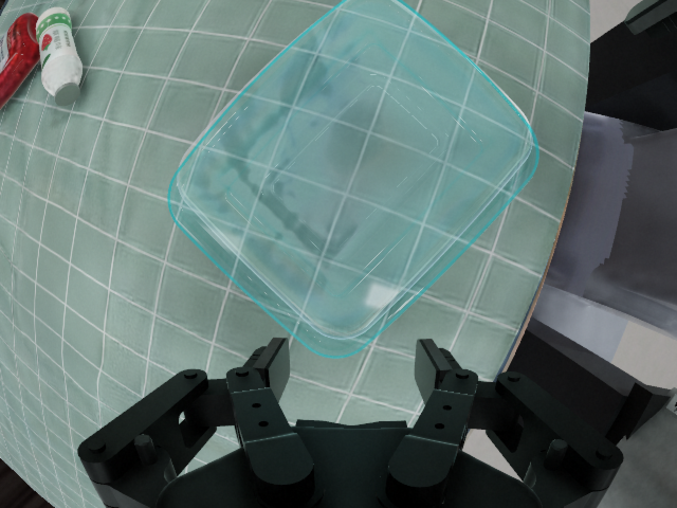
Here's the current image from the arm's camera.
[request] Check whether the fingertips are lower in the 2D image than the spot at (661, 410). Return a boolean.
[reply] False.
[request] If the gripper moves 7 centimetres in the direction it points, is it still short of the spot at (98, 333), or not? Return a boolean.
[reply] False
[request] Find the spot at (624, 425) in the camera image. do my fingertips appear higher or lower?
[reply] Higher.
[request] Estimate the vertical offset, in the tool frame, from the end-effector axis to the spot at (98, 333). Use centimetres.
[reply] 1.7 centimetres down.
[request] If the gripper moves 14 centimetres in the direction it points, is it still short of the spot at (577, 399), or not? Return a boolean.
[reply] False
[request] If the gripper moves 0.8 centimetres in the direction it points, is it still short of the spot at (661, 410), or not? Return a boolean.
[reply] True
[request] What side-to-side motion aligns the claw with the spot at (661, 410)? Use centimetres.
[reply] 30.4 centimetres right.
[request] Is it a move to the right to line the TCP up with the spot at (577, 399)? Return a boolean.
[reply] True
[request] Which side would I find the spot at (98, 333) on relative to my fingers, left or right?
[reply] Left.
